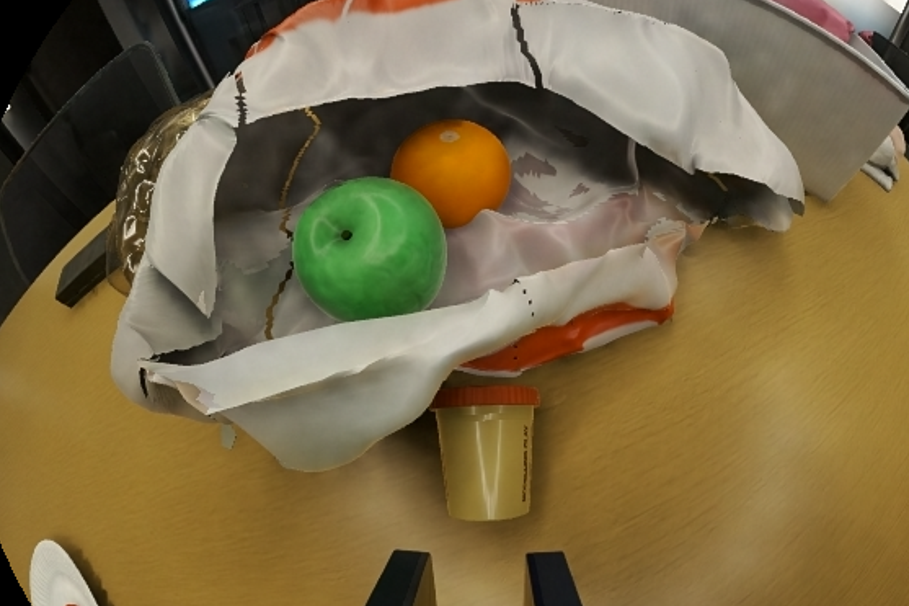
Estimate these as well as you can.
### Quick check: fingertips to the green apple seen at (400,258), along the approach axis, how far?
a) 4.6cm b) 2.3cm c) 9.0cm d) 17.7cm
c)

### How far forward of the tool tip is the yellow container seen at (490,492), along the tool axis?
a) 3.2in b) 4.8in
a)

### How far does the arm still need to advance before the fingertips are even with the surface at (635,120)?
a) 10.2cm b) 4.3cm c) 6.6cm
a)

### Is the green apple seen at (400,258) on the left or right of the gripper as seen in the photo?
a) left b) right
a)

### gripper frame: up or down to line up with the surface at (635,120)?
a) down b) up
b)

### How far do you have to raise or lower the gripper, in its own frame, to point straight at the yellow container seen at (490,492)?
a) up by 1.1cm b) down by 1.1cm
b)

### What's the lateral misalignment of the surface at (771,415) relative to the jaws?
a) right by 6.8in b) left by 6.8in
a)

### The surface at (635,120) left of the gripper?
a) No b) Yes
a)

